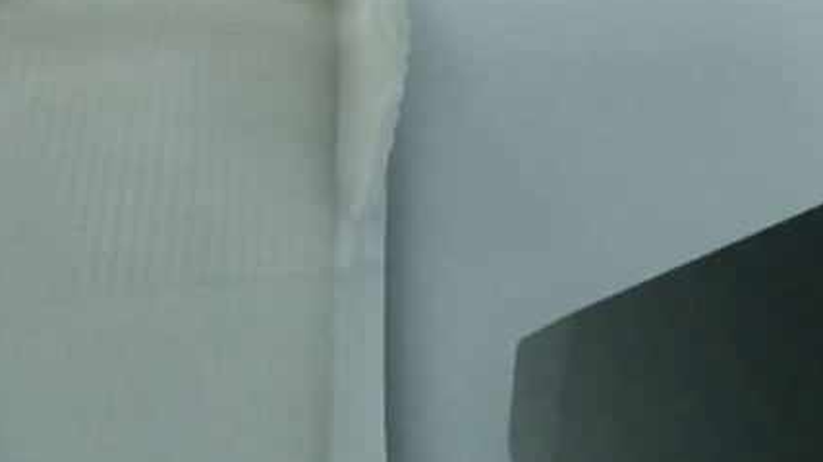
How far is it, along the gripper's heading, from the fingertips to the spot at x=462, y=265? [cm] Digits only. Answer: 7.4
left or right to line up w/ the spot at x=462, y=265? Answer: right
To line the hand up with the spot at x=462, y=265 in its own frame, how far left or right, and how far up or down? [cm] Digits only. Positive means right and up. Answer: (3.1, -3.4)
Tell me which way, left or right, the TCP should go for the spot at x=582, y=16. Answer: right
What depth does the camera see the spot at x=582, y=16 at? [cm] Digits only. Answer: 20.9
